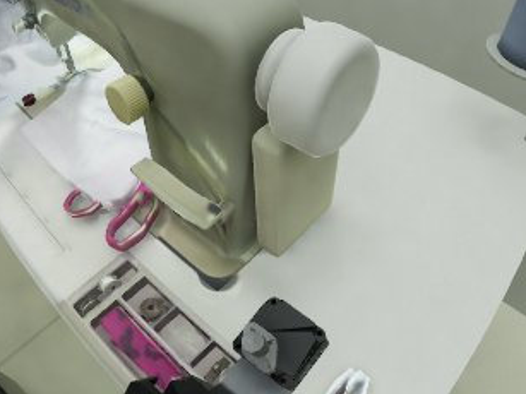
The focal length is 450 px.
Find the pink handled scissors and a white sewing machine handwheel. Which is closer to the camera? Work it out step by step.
Pink handled scissors: pixel (120, 245), depth ≈ 40.1 cm
White sewing machine handwheel: pixel (341, 76), depth ≈ 24.1 cm
Depths: 24.1 < 40.1
Closer to the camera: white sewing machine handwheel
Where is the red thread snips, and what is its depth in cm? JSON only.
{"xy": [350, 379], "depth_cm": 31.0}
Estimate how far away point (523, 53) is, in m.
0.351
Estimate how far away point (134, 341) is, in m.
0.355
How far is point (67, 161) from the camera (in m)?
0.495
